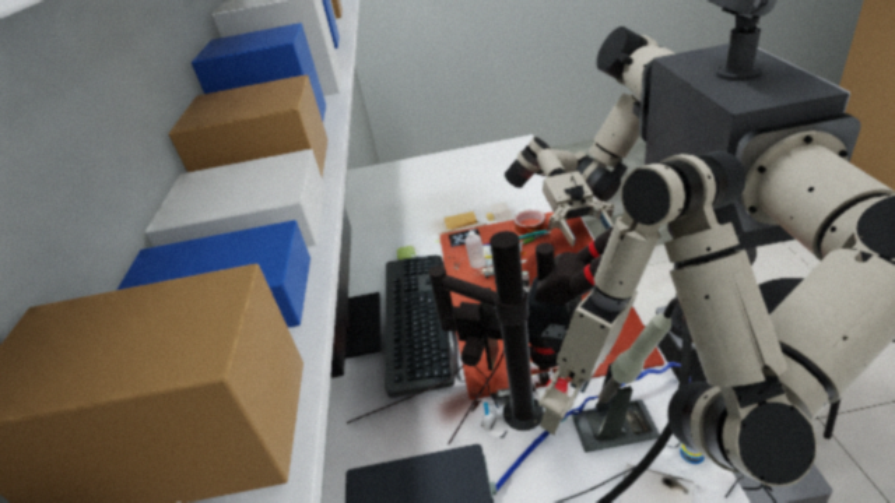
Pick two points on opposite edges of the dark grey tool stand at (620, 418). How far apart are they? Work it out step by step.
Real size ≈ 14.0 cm
Endpoints: (579, 434), (648, 409)
Size in the image = √((648 − 579)² + (434 − 409)²) = 73 px
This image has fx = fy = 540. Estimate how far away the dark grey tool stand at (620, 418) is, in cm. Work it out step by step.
Distance = focal length × real size ÷ size in the image = 540 × 14.0 ÷ 73 = 103.6 cm
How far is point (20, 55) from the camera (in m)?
0.435
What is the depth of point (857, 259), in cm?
56.8
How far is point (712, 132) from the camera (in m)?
0.861
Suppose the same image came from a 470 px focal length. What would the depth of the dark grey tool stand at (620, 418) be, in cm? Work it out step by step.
Distance = focal length × real size ÷ size in the image = 470 × 14.0 ÷ 73 = 90.1 cm
